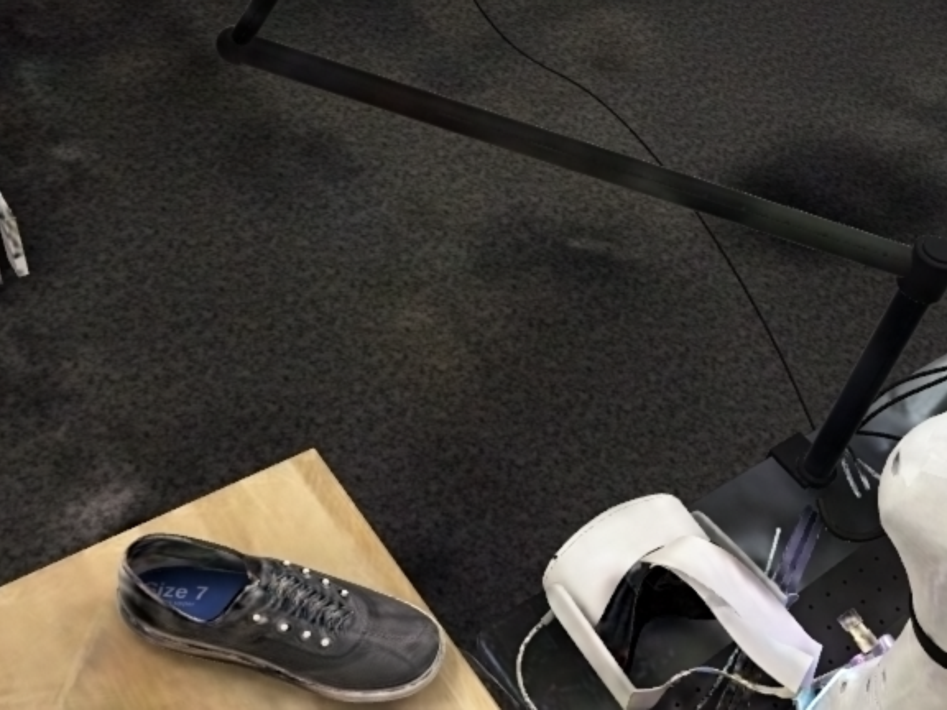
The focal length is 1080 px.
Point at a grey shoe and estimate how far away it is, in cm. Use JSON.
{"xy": [374, 641], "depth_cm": 76.4}
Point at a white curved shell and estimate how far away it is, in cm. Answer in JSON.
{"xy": [701, 574], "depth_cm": 89.2}
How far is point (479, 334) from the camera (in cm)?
221.4
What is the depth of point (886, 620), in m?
1.037
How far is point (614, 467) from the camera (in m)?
2.055
